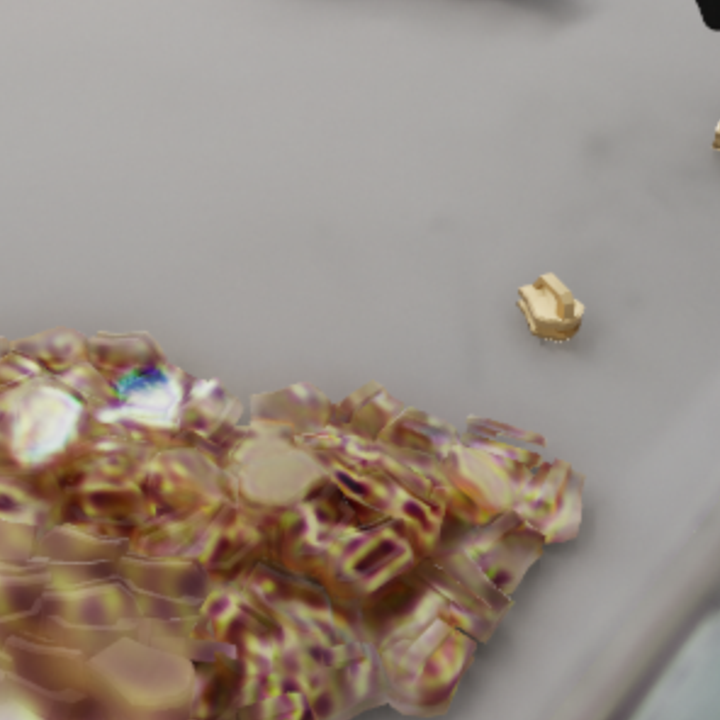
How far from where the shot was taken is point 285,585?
0.458 ft

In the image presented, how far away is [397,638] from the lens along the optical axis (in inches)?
5.56

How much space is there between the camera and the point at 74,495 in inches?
5.81

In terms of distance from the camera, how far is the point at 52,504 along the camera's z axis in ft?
0.481

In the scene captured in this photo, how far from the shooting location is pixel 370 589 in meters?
0.136

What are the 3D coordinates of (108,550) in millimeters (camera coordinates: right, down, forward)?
(-33, 25, 141)

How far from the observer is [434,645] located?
13.5 centimetres

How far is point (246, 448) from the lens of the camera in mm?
157

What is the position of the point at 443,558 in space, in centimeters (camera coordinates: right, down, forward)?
(1.1, 2.6, 14.6)

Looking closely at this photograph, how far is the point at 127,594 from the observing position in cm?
13.2

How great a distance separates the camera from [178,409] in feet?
0.545
